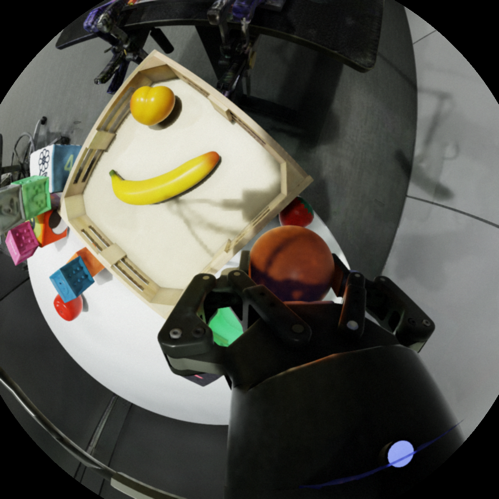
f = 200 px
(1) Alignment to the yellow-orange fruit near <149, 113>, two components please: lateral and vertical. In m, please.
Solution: left: 0.158 / up: 0.157
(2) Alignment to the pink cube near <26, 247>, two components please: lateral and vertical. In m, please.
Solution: left: 0.426 / up: 0.005
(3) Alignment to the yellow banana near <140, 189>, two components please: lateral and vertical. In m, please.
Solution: left: 0.182 / up: 0.059
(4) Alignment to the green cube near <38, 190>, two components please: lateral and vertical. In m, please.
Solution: left: 0.349 / up: 0.091
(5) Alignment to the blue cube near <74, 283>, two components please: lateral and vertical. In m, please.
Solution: left: 0.314 / down: 0.065
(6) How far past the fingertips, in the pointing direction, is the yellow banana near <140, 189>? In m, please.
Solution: 0.082
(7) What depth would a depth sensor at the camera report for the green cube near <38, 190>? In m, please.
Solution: 0.165
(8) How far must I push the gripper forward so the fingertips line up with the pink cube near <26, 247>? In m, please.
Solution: 0.008
